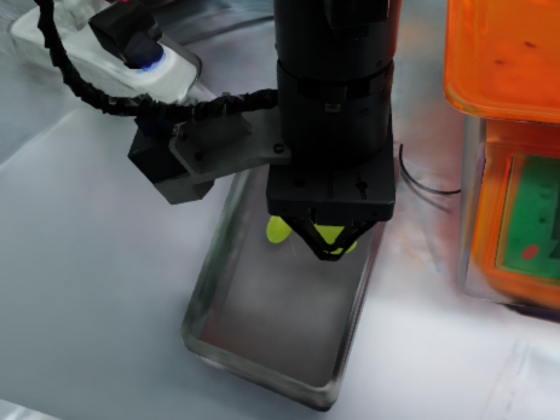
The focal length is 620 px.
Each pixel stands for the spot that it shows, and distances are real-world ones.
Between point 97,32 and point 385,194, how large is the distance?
325 millimetres

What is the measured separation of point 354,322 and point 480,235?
9.8cm

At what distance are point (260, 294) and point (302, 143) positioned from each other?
0.464 feet

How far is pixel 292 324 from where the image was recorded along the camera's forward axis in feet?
1.323

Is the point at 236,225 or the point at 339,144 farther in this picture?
the point at 236,225

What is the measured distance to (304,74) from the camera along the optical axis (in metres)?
0.280

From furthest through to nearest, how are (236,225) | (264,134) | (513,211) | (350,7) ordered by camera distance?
(236,225)
(513,211)
(264,134)
(350,7)

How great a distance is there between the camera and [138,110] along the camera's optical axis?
1.065 feet

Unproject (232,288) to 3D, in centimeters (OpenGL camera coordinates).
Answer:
(-3.2, -5.3, -42.1)

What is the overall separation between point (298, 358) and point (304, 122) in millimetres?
161

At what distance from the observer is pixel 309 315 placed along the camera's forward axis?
16.04 inches

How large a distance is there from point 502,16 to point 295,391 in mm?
281

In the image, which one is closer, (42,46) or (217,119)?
(217,119)

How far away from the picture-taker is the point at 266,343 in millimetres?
396

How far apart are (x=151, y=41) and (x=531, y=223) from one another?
1.127 feet

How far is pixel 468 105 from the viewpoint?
1.155 feet

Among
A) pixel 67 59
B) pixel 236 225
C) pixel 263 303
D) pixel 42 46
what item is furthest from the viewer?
pixel 42 46

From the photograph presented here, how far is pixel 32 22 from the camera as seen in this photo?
1.864 feet

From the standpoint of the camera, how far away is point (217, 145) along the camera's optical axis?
0.348m

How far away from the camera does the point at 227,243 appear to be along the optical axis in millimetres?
430

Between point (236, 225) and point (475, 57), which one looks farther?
point (236, 225)

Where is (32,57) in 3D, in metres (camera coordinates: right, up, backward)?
(-0.234, 0.144, -0.575)

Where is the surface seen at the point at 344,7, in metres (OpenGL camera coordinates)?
(0.024, 0.077, -0.237)
